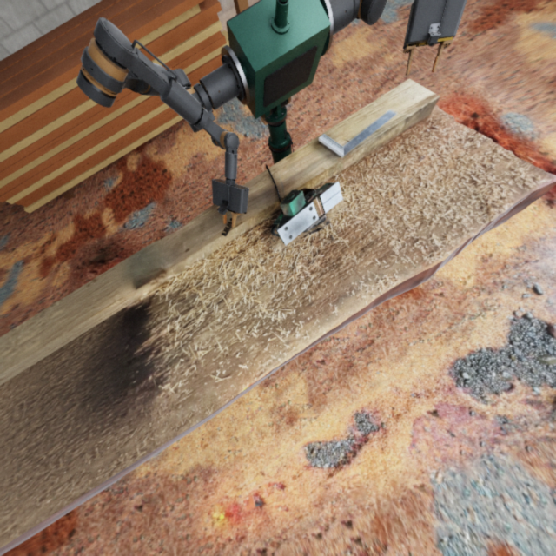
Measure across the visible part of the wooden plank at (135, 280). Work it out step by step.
Real size ≈ 18.2 cm
Edges: (123, 260), (145, 295)
Apparent size = √((145 − 123)² + (295 − 260)²) = 41 px
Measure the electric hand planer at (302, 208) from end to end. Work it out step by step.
Real size ≈ 30.7 cm
Edges: (271, 229), (339, 186)
Apparent size = √((339 − 271)² + (229 − 186)²) = 80 px
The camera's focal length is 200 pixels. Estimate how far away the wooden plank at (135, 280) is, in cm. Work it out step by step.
Distance = focal length × real size / apparent size = 200 × 18.2 / 41 = 88.8 cm
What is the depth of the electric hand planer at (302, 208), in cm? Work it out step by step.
Distance = focal length × real size / apparent size = 200 × 30.7 / 80 = 76.8 cm
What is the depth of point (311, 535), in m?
1.17
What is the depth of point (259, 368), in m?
0.71
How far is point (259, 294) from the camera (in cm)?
78.9
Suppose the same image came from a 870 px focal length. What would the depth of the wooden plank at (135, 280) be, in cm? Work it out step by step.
Distance = focal length × real size / apparent size = 870 × 18.2 / 41 = 386.2 cm
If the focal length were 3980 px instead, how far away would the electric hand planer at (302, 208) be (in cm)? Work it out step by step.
Distance = focal length × real size / apparent size = 3980 × 30.7 / 80 = 1527.3 cm
